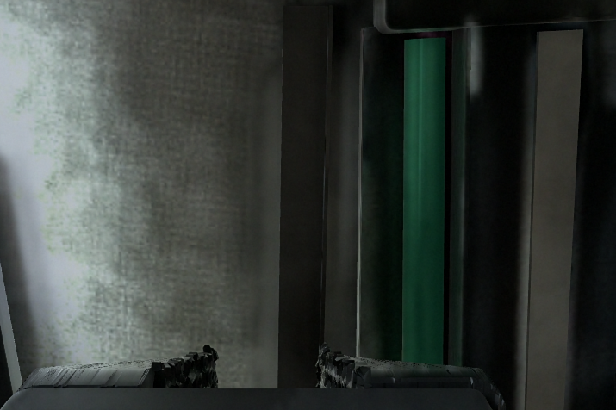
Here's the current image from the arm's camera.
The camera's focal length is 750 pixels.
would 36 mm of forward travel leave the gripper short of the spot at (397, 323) nope
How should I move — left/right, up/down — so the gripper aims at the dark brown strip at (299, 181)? 8 mm to the right, then 46 mm up
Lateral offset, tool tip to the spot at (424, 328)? 41 mm to the right
